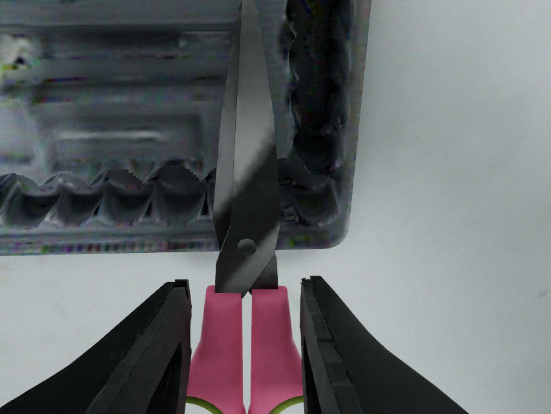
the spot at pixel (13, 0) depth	11.5 cm
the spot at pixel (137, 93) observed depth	13.1 cm
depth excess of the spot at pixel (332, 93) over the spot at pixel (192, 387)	4.3 cm
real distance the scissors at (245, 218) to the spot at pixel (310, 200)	7.6 cm
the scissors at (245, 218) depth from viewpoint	8.7 cm
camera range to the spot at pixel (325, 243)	14.9 cm
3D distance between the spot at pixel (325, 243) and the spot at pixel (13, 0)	11.7 cm
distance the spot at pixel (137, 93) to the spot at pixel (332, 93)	6.4 cm
